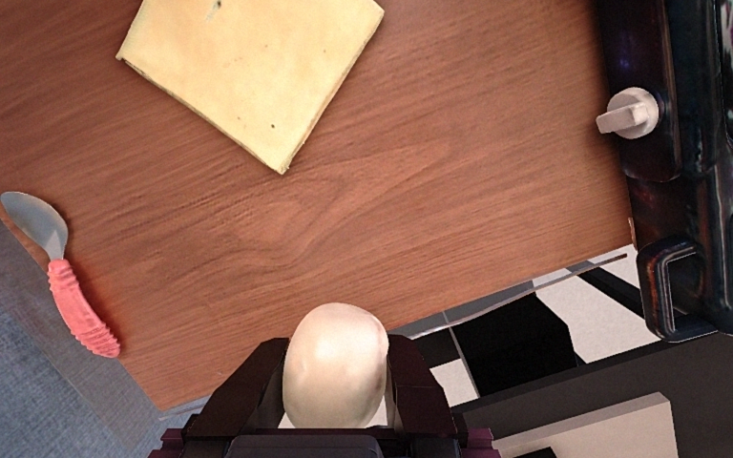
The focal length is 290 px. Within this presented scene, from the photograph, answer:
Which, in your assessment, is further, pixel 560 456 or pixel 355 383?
pixel 560 456

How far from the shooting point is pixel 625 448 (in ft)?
0.834

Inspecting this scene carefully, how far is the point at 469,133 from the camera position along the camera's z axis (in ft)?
0.589

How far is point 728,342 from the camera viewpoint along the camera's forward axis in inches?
9.17

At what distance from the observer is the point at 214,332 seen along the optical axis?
223mm

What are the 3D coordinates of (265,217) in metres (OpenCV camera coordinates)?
(-0.068, -0.008, 0.196)

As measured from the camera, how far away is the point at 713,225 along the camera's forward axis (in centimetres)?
15.1

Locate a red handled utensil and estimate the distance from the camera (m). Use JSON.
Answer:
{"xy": [47, 226], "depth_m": 0.196}

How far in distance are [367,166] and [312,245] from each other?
0.066 metres

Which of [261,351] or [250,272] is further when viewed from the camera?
[250,272]

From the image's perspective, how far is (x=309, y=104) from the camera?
6.55 inches

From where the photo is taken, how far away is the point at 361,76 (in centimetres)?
17.0

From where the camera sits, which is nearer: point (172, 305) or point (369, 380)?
point (369, 380)

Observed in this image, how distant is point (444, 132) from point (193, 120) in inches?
6.08

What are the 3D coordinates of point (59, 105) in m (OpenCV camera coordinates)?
(-0.185, -0.075, 0.175)

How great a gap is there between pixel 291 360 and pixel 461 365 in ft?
3.880

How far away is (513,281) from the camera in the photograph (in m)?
0.210

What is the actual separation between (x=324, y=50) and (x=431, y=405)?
0.560 ft
